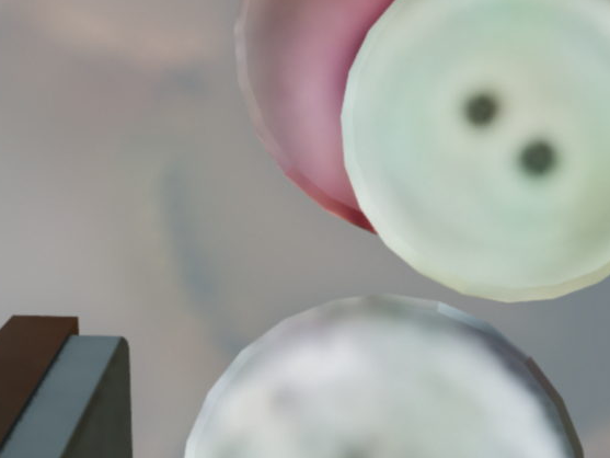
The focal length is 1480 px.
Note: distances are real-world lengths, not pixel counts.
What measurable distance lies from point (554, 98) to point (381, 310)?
0.017 m

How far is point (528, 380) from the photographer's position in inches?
3.62

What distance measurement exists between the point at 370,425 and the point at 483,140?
0.019m

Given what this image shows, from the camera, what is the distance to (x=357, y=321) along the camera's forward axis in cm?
9.3

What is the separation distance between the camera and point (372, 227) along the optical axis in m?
0.094

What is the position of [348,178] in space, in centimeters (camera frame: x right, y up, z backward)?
(0.3, 0.3, -9.4)

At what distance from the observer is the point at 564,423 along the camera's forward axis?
9.2 centimetres

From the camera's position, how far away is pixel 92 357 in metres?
0.076

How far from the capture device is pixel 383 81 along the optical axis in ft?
0.298

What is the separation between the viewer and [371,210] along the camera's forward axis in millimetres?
90

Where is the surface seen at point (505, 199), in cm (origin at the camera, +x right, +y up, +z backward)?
(1.2, 0.2, -9.0)

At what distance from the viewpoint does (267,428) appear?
93mm

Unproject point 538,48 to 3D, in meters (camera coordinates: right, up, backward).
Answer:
(0.014, 0.011, -0.091)

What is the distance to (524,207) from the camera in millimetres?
90
